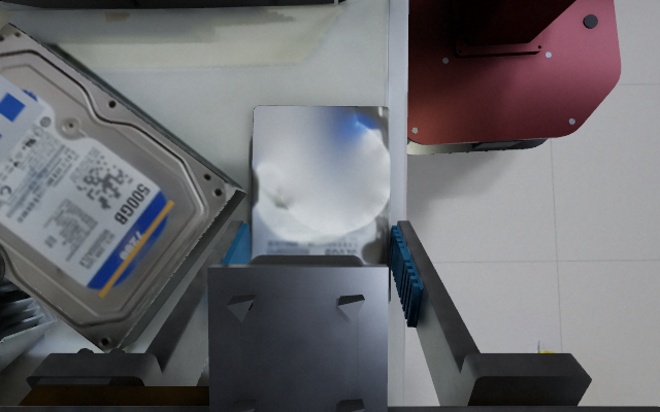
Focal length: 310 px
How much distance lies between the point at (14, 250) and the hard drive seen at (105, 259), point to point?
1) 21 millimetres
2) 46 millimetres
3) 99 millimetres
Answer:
2
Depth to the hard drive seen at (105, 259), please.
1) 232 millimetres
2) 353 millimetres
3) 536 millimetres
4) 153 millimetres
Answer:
4
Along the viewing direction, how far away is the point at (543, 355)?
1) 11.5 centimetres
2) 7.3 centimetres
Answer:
2
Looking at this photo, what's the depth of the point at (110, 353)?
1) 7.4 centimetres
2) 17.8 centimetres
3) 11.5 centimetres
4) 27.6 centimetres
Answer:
1
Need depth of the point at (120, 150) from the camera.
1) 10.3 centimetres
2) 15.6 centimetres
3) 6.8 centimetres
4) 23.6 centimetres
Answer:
2
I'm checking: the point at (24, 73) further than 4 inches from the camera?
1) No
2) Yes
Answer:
2
